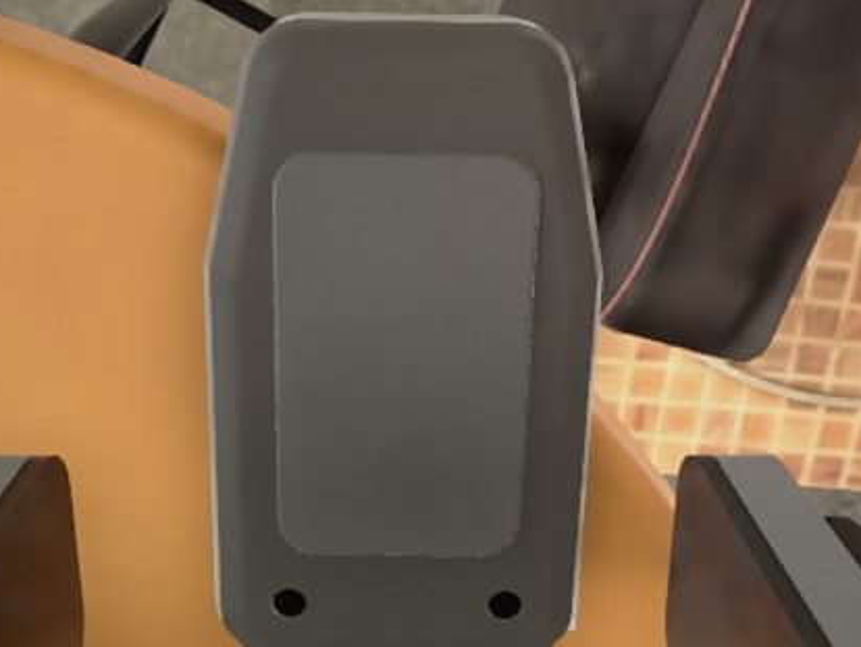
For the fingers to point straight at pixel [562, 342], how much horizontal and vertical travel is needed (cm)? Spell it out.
right: two centimetres; up: one centimetre

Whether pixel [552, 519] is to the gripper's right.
yes

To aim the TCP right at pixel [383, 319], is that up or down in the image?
up

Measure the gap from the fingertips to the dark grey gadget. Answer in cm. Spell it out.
two centimetres

